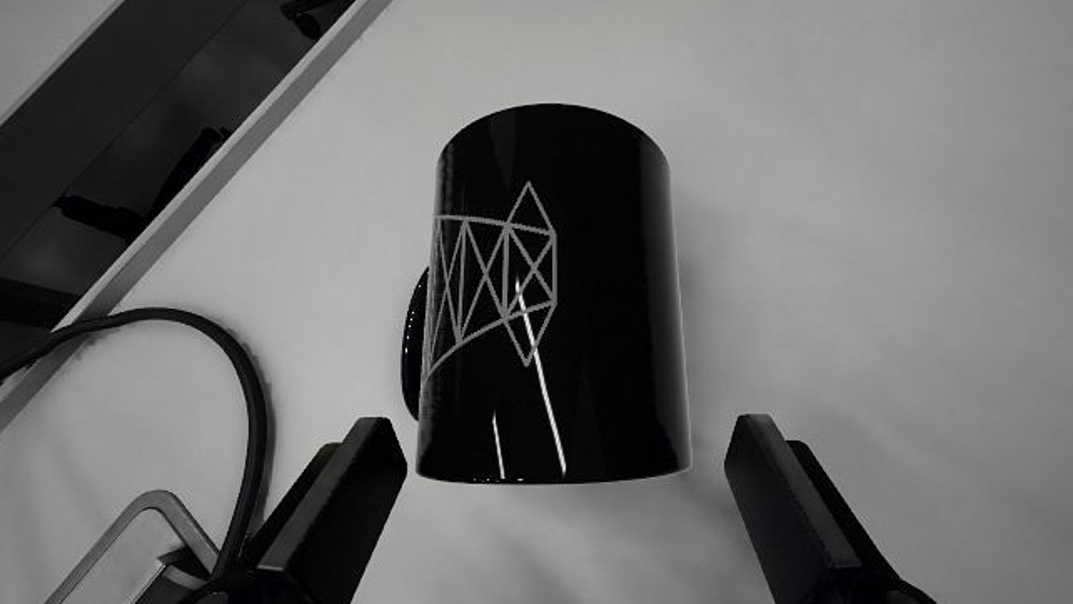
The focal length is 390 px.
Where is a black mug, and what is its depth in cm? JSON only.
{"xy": [548, 351], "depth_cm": 8.7}
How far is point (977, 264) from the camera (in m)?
0.156
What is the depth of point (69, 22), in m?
0.276
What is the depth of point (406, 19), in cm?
23.1
